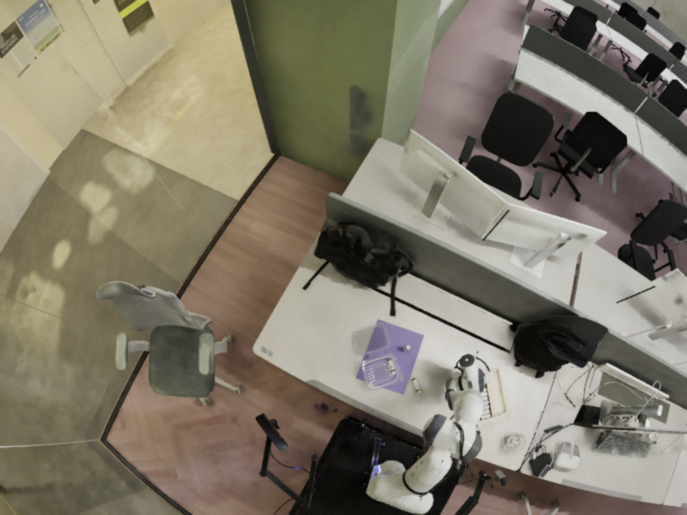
The depth of the chair seen at (x=182, y=349) is 1.87 meters.
By my estimate, the box seen at (x=495, y=396) is 1.50 meters from the camera.
In camera coordinates, the black backpack seen at (x=343, y=247) has a depth of 1.49 meters.
Out of pixel (x=250, y=382) and the clear plastic container seen at (x=374, y=338), closest to the camera is the clear plastic container seen at (x=374, y=338).
Ranking pixel (x=347, y=135) and pixel (x=198, y=325) by depth, the farther comes out as pixel (x=347, y=135).
The z-distance from the camera to pixel (x=244, y=440) is 2.04 meters.
